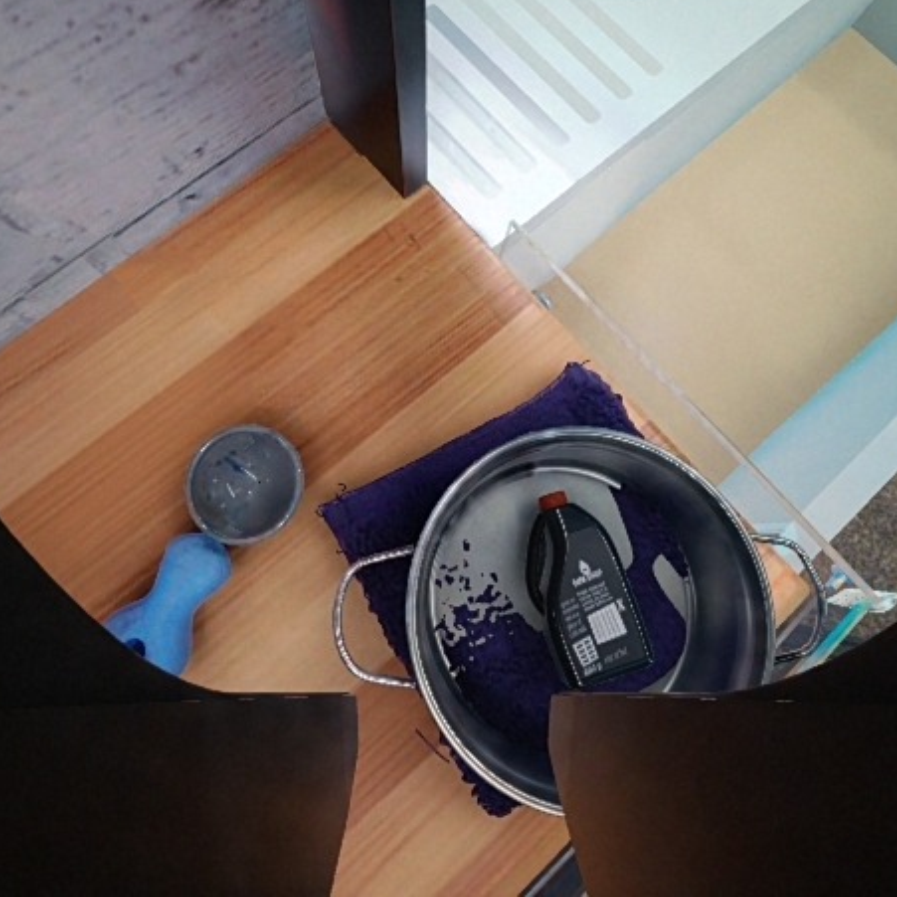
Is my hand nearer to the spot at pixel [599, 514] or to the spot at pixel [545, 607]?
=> The spot at pixel [545, 607]
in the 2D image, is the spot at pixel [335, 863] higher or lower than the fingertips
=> Lower
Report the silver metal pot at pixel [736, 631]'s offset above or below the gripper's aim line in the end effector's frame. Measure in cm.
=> Down: 1.8 cm
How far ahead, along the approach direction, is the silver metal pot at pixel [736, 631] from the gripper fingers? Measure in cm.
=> 4.8 cm
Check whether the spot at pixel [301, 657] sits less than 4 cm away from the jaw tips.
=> No
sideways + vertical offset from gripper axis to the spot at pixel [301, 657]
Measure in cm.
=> Left: 4.5 cm, down: 3.9 cm
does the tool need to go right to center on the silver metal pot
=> Yes
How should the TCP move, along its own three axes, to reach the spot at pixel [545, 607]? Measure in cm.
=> Right: 2.8 cm, down: 1.4 cm, forward: 5.4 cm
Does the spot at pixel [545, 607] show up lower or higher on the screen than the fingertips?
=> Higher
